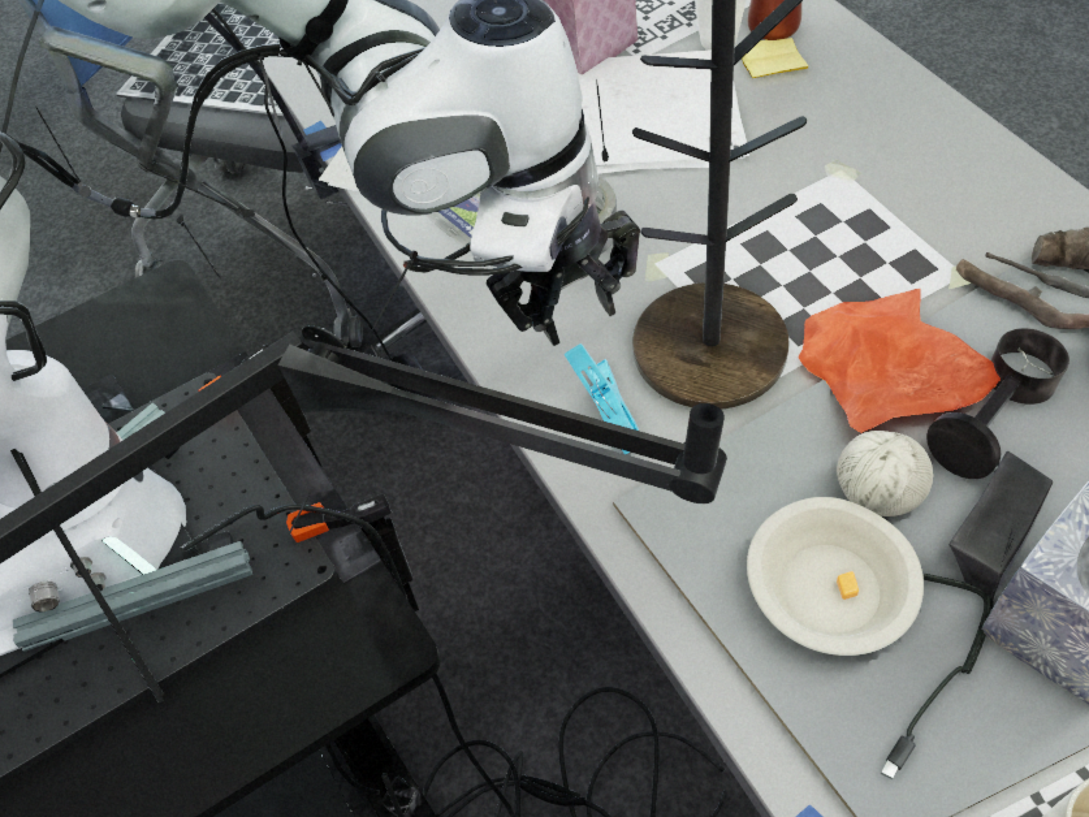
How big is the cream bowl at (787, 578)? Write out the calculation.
Physical size ≈ 15.8 cm
Edges: (753, 536), (915, 617)
Size in the image = √((915 − 753)² + (617 − 536)²) = 181 px
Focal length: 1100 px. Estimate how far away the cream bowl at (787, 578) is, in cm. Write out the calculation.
Depth = focal length × physical size ÷ size in the image = 1100 × 15.8 ÷ 181 = 96.0 cm
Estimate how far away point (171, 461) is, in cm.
111.3
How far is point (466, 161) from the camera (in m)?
0.769
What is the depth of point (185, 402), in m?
0.643
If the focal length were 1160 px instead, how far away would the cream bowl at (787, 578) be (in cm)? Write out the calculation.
Depth = focal length × physical size ÷ size in the image = 1160 × 15.8 ÷ 181 = 101.3 cm
